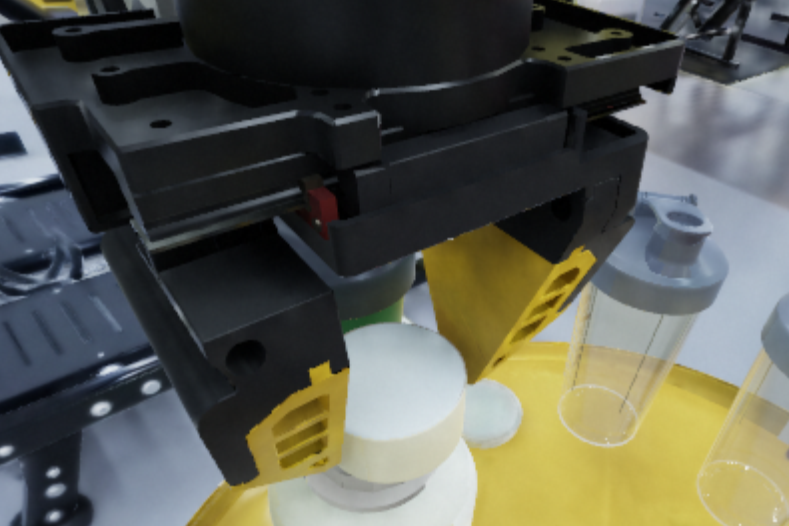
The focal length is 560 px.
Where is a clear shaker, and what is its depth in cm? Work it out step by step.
Position in the image: (612, 401)
Endpoints: (567, 357), (662, 383)
Apparent size = sqrt((662 - 567)**2 + (383 - 357)**2) = 98 px
True size ~ 7.3 cm
Depth = focal length * true size / apparent size = 560 * 7.3 / 98 = 41.7 cm
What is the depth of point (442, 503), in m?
0.177
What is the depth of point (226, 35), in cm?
7.5
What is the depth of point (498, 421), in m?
0.459
